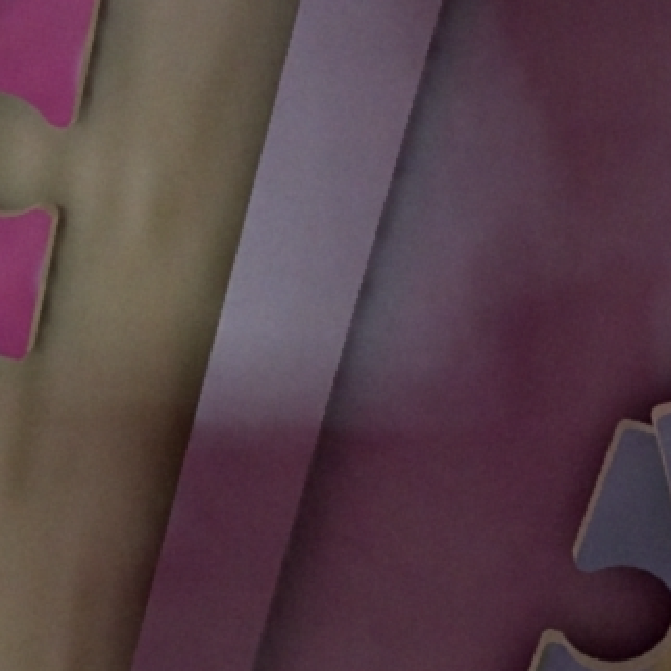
Is the spot at pixel (46, 561) more distant from the camera than 70 millimeters? Format: JSON
=> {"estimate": true}
Is the spot at pixel (636, 480) out past 50 millimeters from the camera? Format: JSON
=> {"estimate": true}
what depth is the spot at pixel (51, 105) at
Give it in mm. Format: JSON
=> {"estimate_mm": 108}
What depth would a depth sensor at the camera report for the spot at pixel (232, 228) in mm? Format: JSON
=> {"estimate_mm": 113}
From this vantage point, how far off is the spot at pixel (182, 597) in mm? Format: JSON
=> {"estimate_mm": 117}
